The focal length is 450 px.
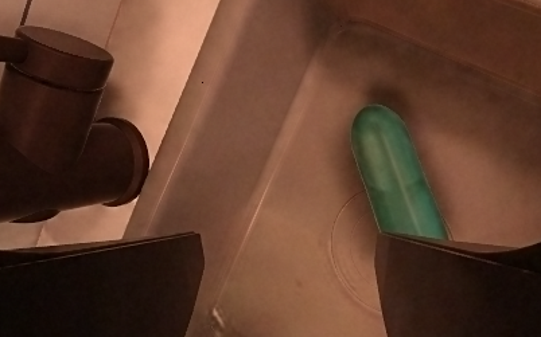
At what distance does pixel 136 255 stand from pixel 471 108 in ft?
0.500

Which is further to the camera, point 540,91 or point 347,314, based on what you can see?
point 347,314

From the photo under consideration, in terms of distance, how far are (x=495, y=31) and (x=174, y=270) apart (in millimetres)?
118

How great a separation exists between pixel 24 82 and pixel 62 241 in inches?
3.90

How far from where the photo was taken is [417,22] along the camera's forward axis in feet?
0.535

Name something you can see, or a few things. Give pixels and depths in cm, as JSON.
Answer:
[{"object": "tap", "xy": [73, 55], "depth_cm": 13.6}]

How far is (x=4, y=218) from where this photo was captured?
14.8cm

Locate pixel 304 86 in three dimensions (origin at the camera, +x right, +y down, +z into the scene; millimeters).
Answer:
(17, -41, 215)

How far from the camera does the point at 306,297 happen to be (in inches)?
9.02

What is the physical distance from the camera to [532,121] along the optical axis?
170 mm

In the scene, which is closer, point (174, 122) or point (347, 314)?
point (174, 122)

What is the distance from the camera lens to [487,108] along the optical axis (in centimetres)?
17.7

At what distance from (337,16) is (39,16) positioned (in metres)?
0.118

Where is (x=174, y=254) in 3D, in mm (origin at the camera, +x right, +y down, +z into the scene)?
(-19, 17, 98)

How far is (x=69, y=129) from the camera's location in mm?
148

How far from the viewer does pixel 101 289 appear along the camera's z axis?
0.068 metres

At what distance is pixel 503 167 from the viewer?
0.177m
